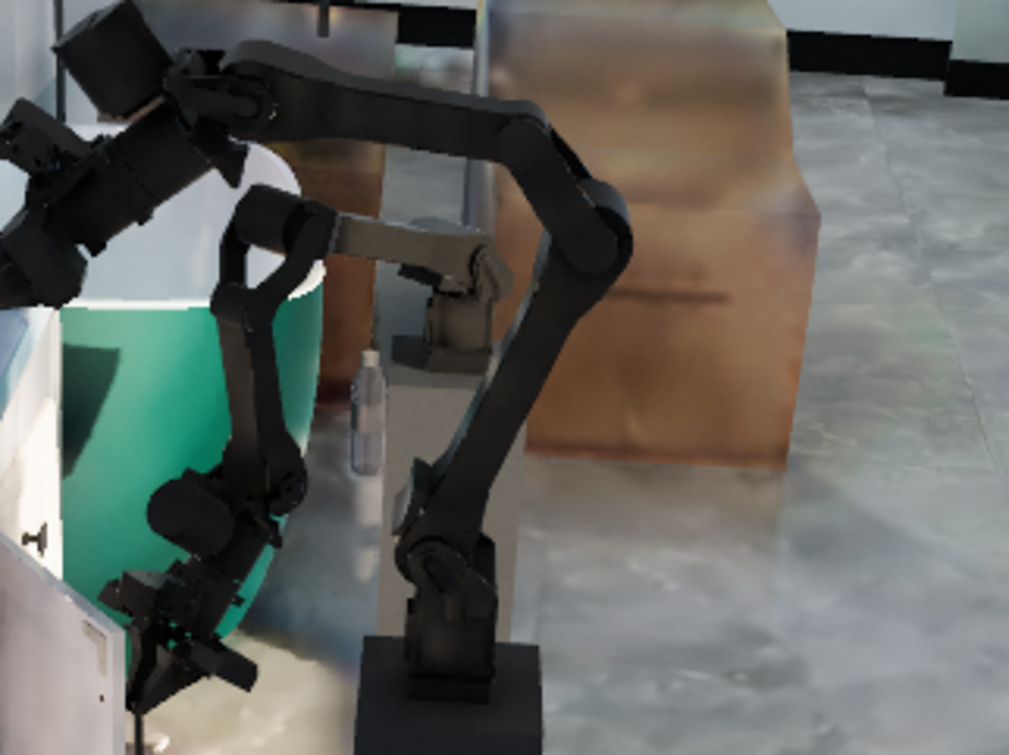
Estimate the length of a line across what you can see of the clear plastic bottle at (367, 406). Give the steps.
Physical size ≈ 21.9 cm
Edges: (365, 475), (370, 351)
Size in the image = √((370 − 365)² + (475 − 351)²) = 124 px
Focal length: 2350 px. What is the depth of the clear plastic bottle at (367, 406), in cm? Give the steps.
Distance = focal length × physical size / size in the image = 2350 × 21.9 / 124 = 415.0 cm
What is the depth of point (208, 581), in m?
2.17
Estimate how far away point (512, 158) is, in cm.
159.8
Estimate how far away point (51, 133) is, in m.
1.58
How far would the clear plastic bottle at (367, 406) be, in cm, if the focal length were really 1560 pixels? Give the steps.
Distance = focal length × physical size / size in the image = 1560 × 21.9 / 124 = 275.5 cm
